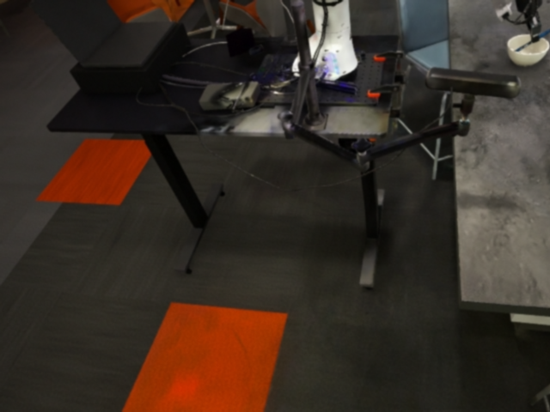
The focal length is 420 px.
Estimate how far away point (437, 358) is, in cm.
178.9
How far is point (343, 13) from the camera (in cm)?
126.3
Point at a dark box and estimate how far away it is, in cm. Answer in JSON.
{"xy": [114, 84], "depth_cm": 153.5}
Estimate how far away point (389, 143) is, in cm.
86.3
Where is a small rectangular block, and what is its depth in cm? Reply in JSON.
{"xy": [214, 101], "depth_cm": 139.7}
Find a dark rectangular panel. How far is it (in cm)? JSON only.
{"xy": [83, 33], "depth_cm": 153.4}
